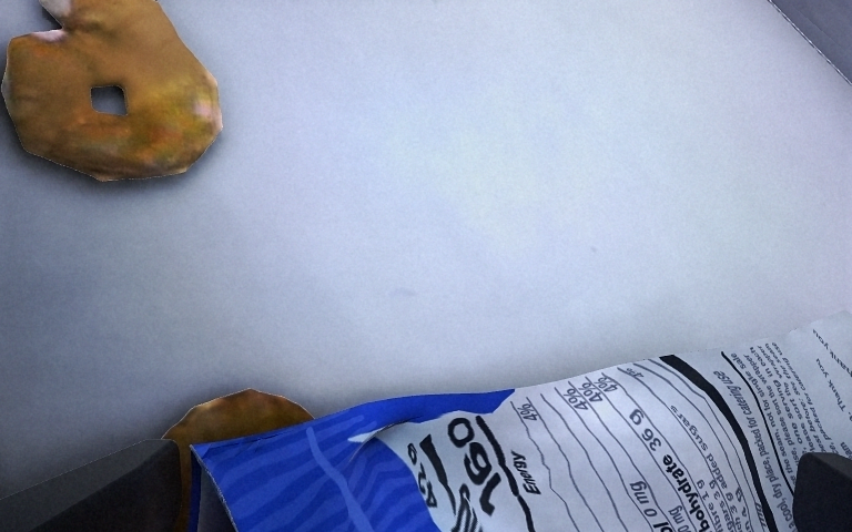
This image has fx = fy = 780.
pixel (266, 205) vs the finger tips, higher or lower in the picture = Higher.
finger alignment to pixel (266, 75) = Left: 2 inches; up: 2 inches.
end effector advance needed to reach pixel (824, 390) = 2 inches.
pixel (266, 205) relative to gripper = Left: 2 inches; up: 1 inch; forward: 2 inches.
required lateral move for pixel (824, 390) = Right.
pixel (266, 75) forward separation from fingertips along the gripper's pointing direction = 3 inches.
